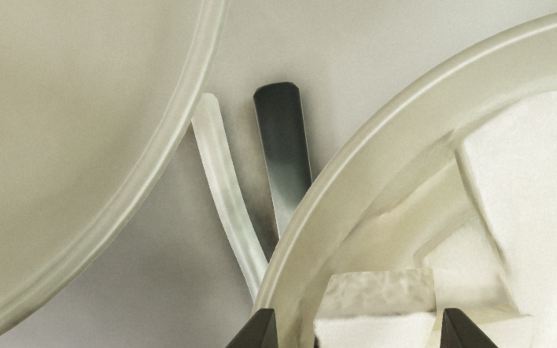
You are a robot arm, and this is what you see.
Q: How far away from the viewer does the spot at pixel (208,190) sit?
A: 19.5 centimeters.
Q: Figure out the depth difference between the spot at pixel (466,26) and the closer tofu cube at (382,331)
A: 6.2 centimeters.
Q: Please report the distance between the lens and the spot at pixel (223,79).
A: 19.6 centimeters.
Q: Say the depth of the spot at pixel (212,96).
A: 18.8 centimeters.
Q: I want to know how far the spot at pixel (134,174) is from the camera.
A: 12.0 centimeters.
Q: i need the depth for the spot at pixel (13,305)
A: 12.2 centimeters.
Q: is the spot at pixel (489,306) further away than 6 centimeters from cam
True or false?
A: True.
